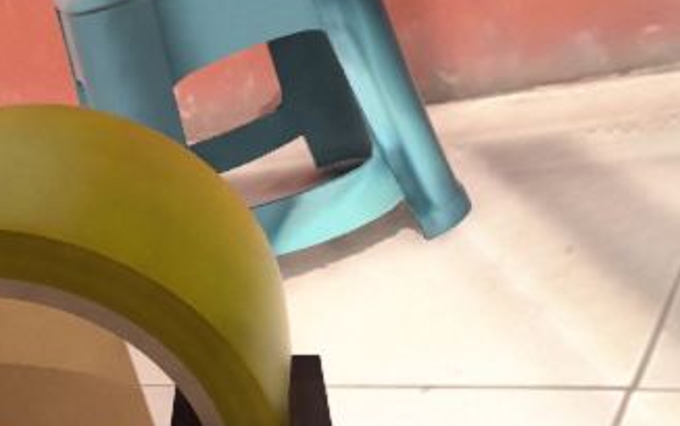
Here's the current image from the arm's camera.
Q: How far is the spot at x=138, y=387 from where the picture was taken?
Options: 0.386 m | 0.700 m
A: 0.386 m
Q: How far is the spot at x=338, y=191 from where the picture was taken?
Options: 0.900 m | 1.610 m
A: 0.900 m
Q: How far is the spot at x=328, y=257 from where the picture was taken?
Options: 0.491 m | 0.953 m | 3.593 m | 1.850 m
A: 0.953 m
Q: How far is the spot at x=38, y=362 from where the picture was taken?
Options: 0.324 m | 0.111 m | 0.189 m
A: 0.324 m
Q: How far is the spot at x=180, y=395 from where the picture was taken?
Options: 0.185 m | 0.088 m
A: 0.185 m
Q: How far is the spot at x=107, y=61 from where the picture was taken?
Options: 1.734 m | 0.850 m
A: 0.850 m
